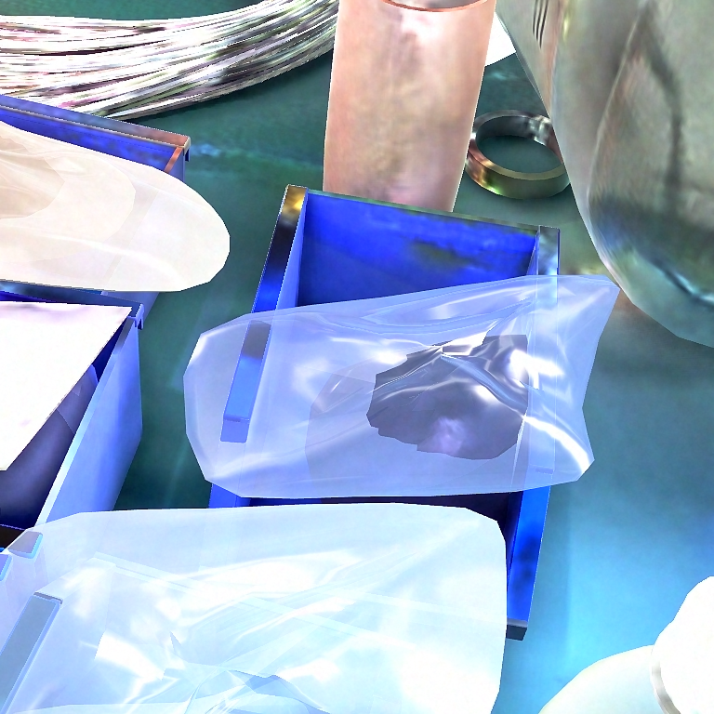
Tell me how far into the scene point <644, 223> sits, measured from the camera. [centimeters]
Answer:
54.9 centimetres.
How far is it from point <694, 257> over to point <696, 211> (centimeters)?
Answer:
approx 2.3 centimetres
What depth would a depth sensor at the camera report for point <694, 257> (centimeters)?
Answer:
53.5 centimetres or so.
